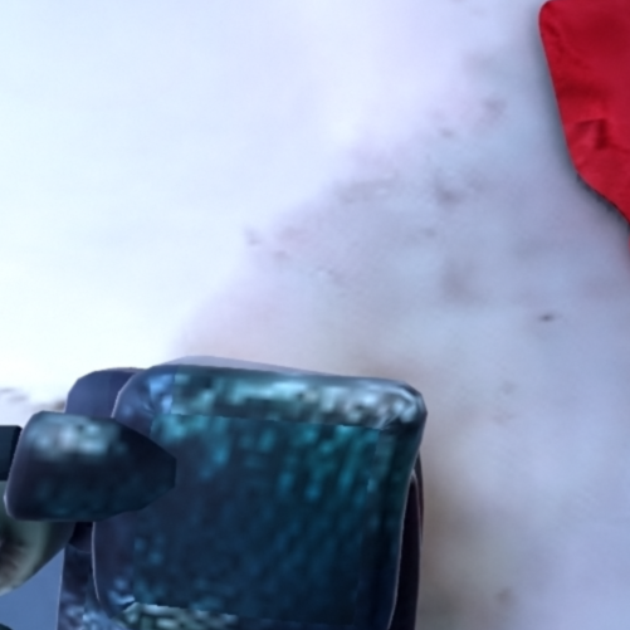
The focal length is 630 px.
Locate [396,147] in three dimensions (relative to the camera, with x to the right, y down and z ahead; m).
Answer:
(0.037, -0.076, 0.295)

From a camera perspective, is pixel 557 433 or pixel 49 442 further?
pixel 557 433

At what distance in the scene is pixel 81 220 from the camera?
0.288 meters

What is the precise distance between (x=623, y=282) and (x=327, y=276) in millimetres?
134

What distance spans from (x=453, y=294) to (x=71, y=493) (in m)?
0.225

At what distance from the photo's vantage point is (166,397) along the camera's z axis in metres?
0.099

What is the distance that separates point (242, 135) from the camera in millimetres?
294

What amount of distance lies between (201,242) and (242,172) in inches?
1.44

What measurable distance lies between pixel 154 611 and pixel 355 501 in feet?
0.121

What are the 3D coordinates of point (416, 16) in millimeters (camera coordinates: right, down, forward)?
(46, -135, 302)

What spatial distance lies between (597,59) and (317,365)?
0.595ft

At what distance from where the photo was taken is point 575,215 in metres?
0.295

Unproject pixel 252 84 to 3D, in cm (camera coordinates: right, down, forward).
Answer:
(-2.9, -10.5, 29.6)

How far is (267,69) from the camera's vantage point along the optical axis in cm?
29.7

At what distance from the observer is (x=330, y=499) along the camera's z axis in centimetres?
9.9

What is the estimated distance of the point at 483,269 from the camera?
29.1cm

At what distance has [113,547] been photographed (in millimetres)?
95

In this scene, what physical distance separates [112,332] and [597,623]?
10.12 inches

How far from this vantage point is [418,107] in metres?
0.298

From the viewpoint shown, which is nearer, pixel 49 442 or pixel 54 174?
pixel 49 442

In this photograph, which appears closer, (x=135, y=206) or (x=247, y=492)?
(x=247, y=492)
